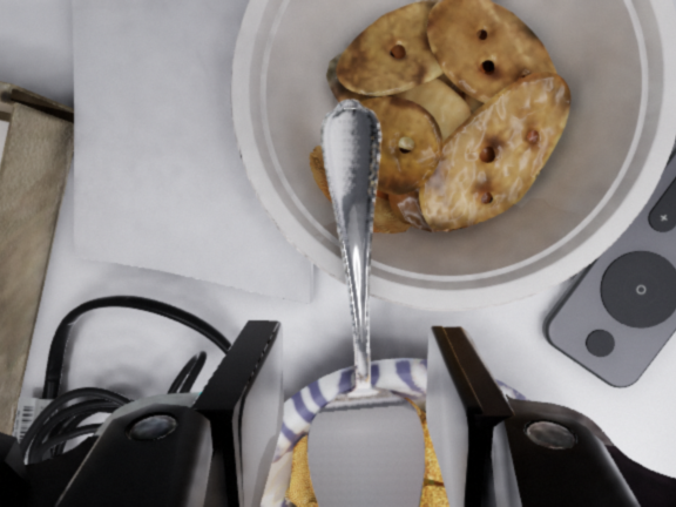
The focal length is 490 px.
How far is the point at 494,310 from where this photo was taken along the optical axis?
22.4 centimetres

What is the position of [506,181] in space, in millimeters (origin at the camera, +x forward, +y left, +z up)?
(204, -71, 30)

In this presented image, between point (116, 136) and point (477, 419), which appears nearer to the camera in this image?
point (477, 419)

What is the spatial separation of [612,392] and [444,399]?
0.180 m

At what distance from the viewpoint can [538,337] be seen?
0.728ft

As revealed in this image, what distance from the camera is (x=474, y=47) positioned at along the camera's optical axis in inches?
7.86

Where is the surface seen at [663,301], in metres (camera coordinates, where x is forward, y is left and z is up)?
(0.206, -0.141, -0.021)

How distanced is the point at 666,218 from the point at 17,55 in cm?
31.4

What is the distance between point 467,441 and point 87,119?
0.768ft

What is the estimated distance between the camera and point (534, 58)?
20.0 centimetres

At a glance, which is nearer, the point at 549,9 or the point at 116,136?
the point at 549,9

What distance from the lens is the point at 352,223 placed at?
0.521 ft

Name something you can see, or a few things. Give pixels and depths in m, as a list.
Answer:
- silver metal utensil (383, 440): 0.200 m
- brown snack (519, 162): 0.203 m
- off-white bowl (448, 271): 0.177 m
- coiled black cable (110, 405): 0.217 m

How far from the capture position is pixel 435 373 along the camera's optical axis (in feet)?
0.289

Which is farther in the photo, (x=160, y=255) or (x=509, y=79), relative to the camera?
(x=160, y=255)

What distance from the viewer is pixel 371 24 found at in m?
0.209

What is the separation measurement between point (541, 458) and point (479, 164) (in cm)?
16.7

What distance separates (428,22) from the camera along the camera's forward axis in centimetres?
20.1
